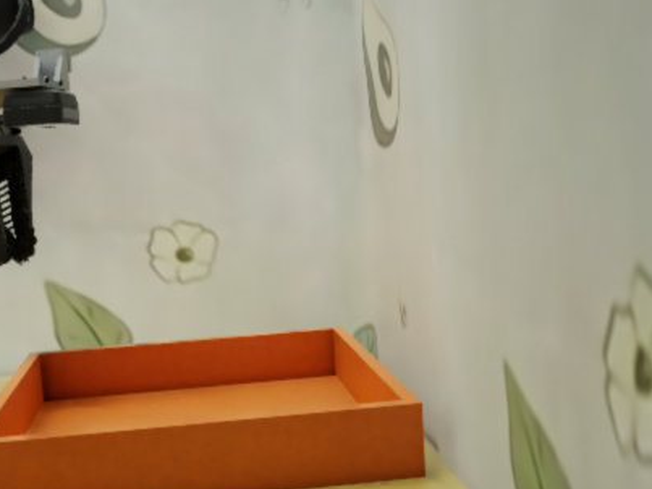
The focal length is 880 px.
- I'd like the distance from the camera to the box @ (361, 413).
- About 0.443 meters.
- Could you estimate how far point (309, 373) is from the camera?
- 0.648 meters or so.
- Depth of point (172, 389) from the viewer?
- Looks like 0.632 meters.
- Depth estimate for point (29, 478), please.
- Approximately 0.418 meters.
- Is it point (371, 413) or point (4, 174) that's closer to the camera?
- Point (371, 413), it seems.
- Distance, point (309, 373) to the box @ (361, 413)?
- Approximately 0.207 meters.
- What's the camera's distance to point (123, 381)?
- The depth is 0.625 meters.
